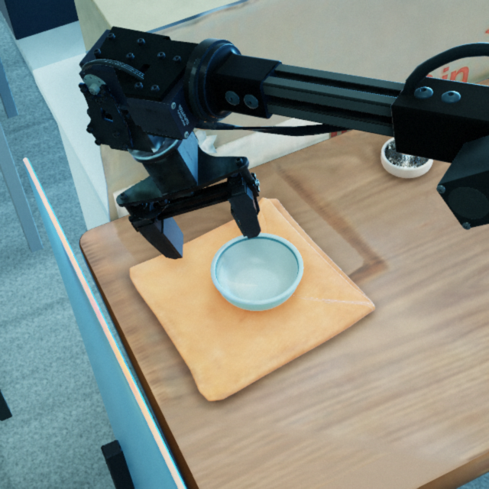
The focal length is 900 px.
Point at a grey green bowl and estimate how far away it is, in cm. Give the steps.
Location: (234, 270)
Edge pixels: (210, 272), (303, 272)
Size in the image = 303 - 210 = 93 px
Actual size ~ 7.1 cm
Distance from the camera = focal length * actual size / size in the image = 900 * 7.1 / 93 = 68.7 cm
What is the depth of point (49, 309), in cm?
161.5
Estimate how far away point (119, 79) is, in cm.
51.6
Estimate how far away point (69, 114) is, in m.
1.055
